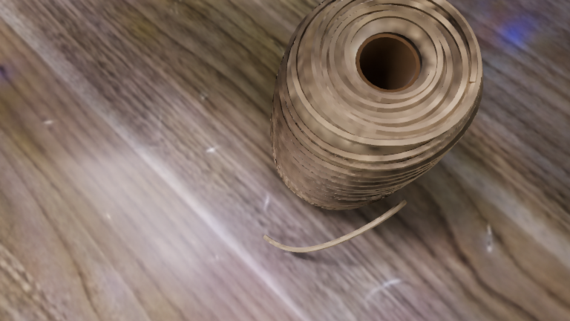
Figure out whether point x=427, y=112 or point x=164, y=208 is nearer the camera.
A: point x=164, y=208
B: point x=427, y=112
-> B
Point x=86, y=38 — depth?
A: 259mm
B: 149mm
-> A
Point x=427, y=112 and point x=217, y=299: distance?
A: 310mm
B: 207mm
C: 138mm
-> C
